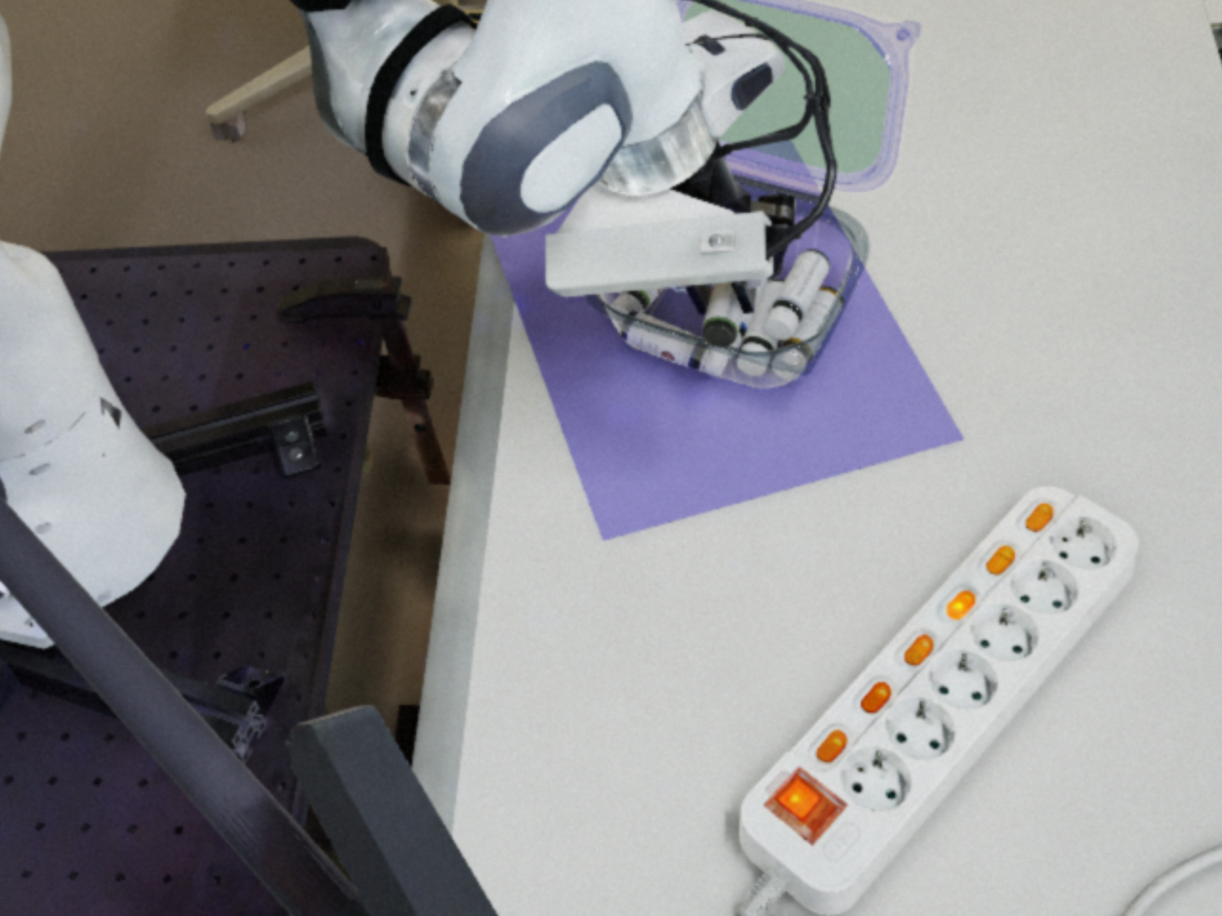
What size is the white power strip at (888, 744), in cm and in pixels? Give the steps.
Actual span ≈ 34.1 cm
Endpoints: (745, 914), (1095, 503)
Span in the image = √((1095 − 745)² + (914 − 503)²) = 540 px
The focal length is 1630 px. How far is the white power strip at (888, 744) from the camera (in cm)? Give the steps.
Depth = focal length × actual span ÷ span in the image = 1630 × 34.1 ÷ 540 = 102.9 cm
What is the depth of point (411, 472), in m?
2.075
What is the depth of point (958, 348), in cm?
117.8
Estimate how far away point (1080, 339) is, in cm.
116.6
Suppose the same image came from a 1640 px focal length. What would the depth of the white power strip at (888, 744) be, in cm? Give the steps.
Depth = focal length × actual span ÷ span in the image = 1640 × 34.1 ÷ 540 = 103.6 cm
